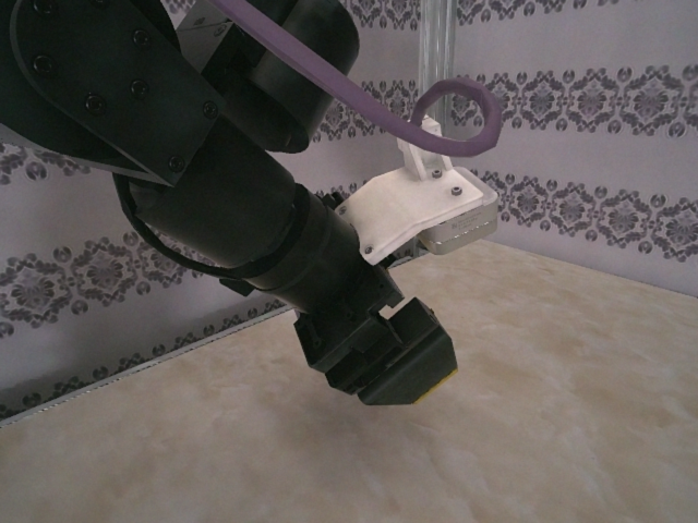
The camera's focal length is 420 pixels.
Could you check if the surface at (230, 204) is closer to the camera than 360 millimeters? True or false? True.
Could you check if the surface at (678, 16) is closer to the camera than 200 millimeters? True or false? False.
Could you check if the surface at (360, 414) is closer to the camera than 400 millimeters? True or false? True.
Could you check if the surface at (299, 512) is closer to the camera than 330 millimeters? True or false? True.
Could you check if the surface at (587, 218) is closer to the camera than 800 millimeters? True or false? True.
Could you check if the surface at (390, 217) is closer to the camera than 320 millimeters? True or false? True.
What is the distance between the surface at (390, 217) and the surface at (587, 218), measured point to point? I get 424 millimeters.
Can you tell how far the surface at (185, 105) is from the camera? It's about 133 millimeters away.
